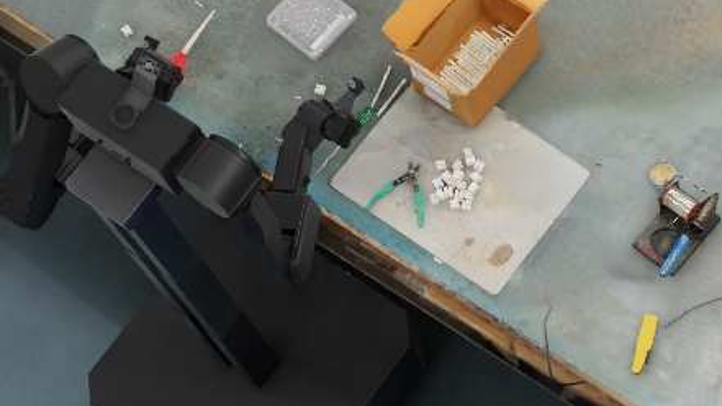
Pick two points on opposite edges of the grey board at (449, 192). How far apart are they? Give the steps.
Physical size ≈ 34.3 cm
Opposite edges: (416, 243), (504, 111)
Size in the image = √((504 - 416)² + (243 - 111)²) = 159 px
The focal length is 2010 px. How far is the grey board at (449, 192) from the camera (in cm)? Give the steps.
Depth = focal length × physical size / size in the image = 2010 × 34.3 / 159 = 433.6 cm
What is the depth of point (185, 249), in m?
4.00
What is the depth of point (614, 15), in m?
4.29
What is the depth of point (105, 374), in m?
4.73
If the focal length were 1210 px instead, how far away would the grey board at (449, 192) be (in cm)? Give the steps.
Depth = focal length × physical size / size in the image = 1210 × 34.3 / 159 = 261.0 cm
